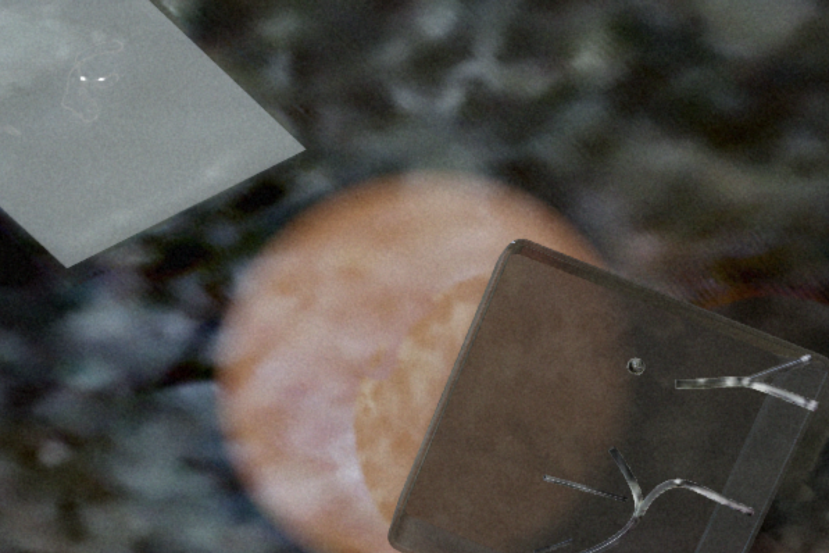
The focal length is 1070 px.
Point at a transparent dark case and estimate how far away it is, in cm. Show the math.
Pixel: (604, 467)
Edges: (444, 386), (766, 515)
Size in pixels = √((766 − 444)² + (515 − 386)²) = 347 px
True size ≈ 6.2 cm
Distance = focal length × true size ÷ size in pixels = 1070 × 6.2 ÷ 347 = 19.1 cm
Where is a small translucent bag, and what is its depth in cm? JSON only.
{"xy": [35, 88], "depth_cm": 18.5}
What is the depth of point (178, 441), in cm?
20.1
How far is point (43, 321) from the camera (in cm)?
19.6
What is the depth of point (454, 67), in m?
0.19
